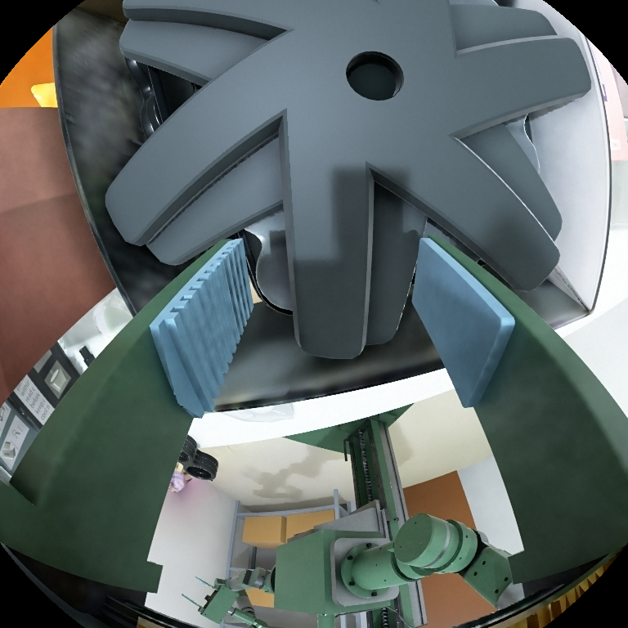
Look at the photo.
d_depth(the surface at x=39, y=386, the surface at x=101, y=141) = 13.0 cm
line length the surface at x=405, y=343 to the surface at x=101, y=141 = 20.0 cm
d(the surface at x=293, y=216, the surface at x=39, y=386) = 40.6 cm
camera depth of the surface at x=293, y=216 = 9.6 cm
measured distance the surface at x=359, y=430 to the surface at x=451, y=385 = 72.8 cm
